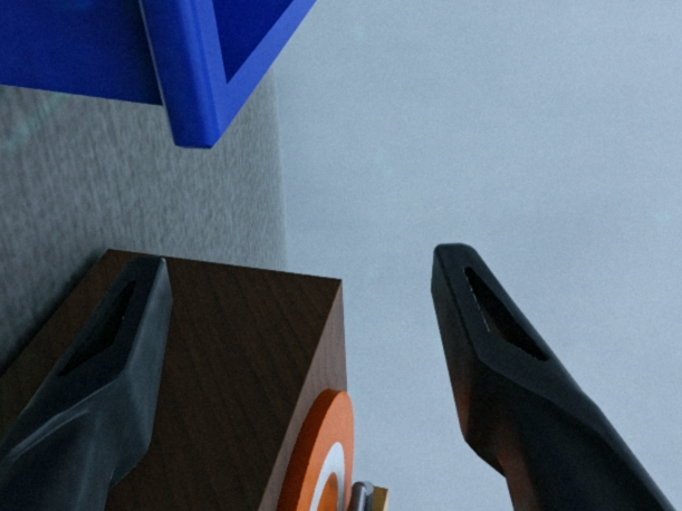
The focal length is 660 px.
Q1. Depth comparison between the spot at (x=88, y=52) and the spot at (x=248, y=443): which is farther?
A1. the spot at (x=248, y=443)

Q2. How far is the spot at (x=226, y=222) from where the picture was taken? In inches, please.
A2. 10.4 inches

Q3. Along the viewing direction, how far away is the spot at (x=532, y=112)? In inches, please.
A3. 23.0 inches

Q4. Can you estimate how far the spot at (x=88, y=52) is from the spot at (x=226, y=222)? In inches, please.
A4. 7.7 inches

Q5. I'd like to know how much farther the spot at (x=399, y=407) is than the spot at (x=560, y=282) from where the camera is. In inches, please.
A5. 4.8 inches

Q6. depth of the spot at (x=86, y=40)
In inches, please.
A6. 2.7 inches

